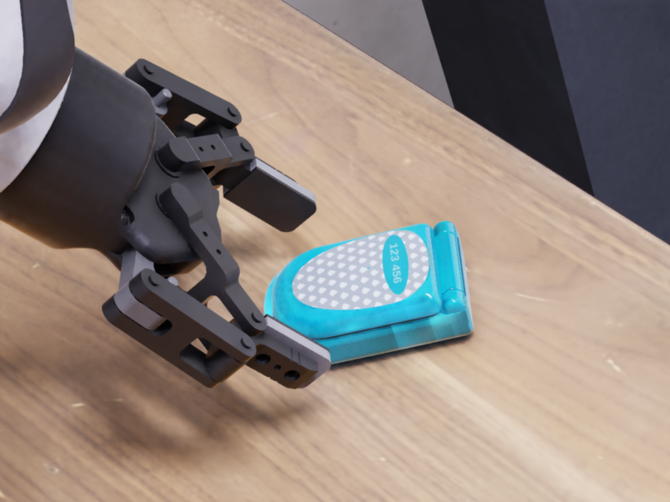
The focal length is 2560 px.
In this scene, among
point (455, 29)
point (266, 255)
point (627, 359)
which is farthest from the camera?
point (455, 29)

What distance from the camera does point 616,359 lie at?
3.483 ft

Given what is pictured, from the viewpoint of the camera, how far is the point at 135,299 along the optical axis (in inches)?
39.10

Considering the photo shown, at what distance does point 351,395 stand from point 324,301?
0.042m

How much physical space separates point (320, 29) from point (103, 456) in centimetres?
26.7

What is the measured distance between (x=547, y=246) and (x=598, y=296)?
0.130ft

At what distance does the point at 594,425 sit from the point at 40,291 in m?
0.281

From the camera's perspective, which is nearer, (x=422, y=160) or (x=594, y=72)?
(x=422, y=160)

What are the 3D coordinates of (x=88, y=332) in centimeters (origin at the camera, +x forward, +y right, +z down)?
(115.0, -11.1, 3.7)

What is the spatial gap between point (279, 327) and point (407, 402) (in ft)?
0.233

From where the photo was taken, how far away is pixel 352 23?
232.0 cm

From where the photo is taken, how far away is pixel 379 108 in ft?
3.945

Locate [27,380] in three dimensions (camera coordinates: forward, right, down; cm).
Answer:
(113.9, -13.7, 5.8)

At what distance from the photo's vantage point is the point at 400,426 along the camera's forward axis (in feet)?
3.499

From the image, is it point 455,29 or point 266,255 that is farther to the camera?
point 455,29

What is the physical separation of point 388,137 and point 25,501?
9.60 inches

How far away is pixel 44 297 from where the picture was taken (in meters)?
1.172

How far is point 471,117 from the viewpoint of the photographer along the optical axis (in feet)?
5.839

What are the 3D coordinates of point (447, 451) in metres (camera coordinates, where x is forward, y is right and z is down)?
(1.051, 0.046, 0.083)

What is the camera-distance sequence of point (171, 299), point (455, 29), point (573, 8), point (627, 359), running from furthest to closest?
1. point (455, 29)
2. point (573, 8)
3. point (627, 359)
4. point (171, 299)

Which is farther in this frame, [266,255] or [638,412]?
[266,255]

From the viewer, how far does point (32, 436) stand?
3.658ft

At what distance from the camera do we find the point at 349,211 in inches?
45.69
